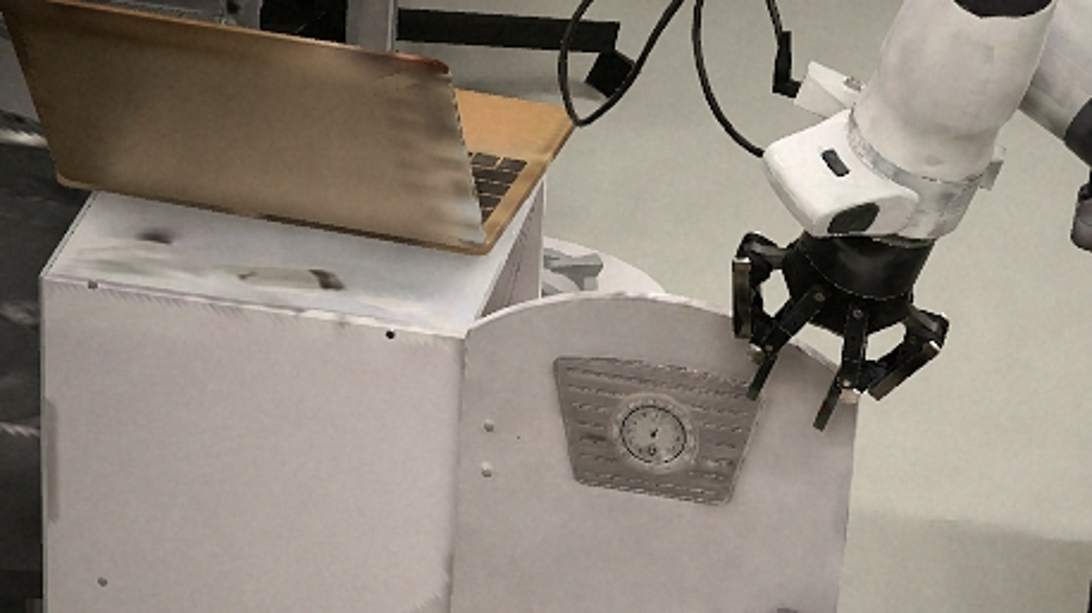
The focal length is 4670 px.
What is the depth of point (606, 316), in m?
2.934
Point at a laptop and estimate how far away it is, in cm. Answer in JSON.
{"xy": [191, 144], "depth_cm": 302.9}
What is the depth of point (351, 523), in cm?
305.0
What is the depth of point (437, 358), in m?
2.978
